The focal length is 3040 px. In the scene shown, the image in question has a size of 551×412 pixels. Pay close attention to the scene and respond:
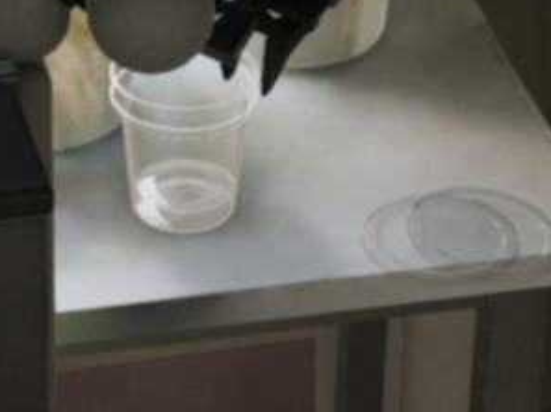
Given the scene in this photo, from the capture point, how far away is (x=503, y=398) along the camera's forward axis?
253.9cm

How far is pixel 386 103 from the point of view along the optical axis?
2601 millimetres

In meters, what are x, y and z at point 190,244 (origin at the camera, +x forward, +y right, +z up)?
(2.414, -0.068, -0.030)

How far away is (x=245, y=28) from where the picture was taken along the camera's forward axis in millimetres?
2232

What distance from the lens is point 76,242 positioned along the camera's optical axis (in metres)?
2.411

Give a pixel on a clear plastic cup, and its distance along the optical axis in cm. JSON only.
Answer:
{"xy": [166, 180], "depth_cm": 239.3}

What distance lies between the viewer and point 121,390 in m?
3.135

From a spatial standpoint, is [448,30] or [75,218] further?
[448,30]

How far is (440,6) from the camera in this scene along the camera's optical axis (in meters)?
2.741

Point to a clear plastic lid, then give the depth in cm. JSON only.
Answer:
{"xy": [483, 253], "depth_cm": 239.2}

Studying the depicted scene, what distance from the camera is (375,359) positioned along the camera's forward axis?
300.2cm

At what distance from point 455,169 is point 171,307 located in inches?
11.84

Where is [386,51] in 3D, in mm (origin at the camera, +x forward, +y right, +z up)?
(2673, 98, 136)

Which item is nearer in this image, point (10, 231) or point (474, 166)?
point (10, 231)

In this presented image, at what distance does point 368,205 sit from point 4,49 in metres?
0.645

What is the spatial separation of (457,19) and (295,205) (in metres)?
0.340

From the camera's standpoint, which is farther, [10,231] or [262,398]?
[262,398]

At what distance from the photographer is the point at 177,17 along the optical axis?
183.9cm

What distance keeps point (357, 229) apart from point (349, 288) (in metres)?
0.070
